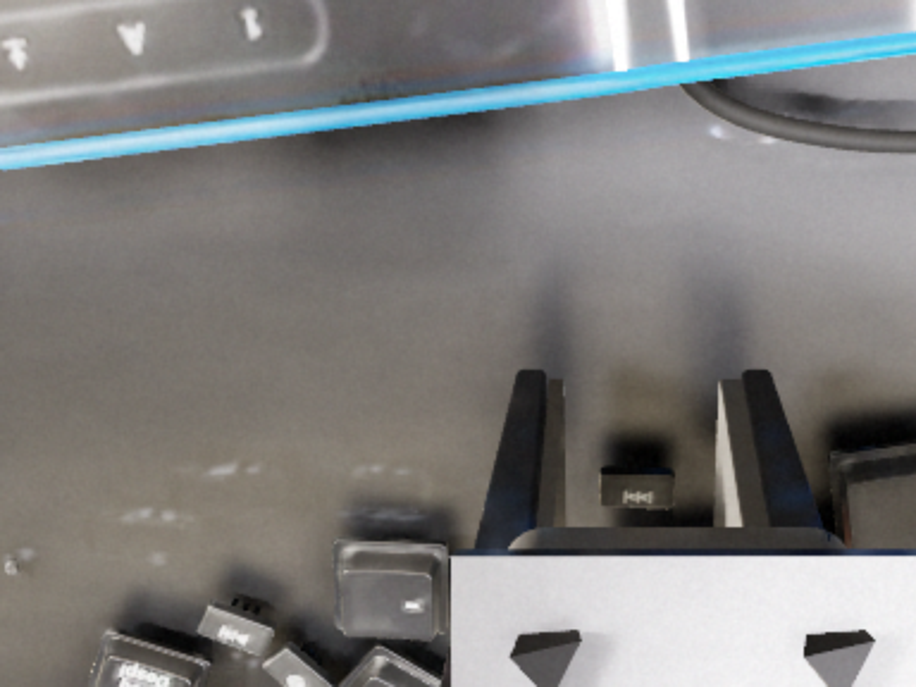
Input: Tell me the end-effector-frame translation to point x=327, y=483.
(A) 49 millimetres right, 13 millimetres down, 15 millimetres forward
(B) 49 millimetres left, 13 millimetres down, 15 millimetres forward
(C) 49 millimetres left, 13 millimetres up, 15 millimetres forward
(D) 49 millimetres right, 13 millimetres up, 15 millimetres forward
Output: (B)
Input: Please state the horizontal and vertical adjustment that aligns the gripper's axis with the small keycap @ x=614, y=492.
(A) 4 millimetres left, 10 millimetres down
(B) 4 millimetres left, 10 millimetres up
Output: (A)
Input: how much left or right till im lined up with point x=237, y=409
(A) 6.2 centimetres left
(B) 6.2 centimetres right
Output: (A)
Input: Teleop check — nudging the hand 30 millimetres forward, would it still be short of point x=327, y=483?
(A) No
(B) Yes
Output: (A)
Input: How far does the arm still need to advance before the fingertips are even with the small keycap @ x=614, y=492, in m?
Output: 0.008 metres
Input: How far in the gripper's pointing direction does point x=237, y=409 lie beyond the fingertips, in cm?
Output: 1.5 centimetres
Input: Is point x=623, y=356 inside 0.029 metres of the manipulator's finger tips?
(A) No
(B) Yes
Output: (B)
